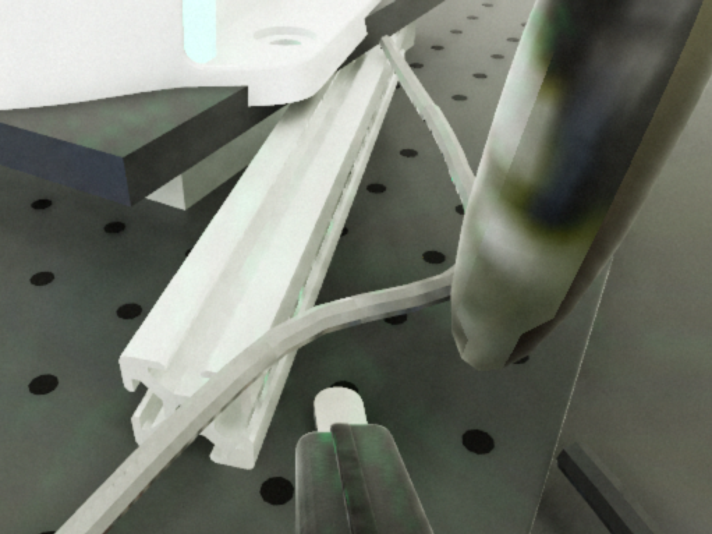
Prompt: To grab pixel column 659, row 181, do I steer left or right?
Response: Right.

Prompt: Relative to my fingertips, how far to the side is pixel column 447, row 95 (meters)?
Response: Right by 0.052 meters.

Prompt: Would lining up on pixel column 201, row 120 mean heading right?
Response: No.

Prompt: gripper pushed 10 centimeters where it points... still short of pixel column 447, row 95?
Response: Yes.

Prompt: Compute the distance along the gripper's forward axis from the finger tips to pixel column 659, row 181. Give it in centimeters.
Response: 14.4 centimeters.

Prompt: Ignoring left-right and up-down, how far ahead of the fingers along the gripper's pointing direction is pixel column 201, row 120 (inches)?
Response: 3.3 inches.

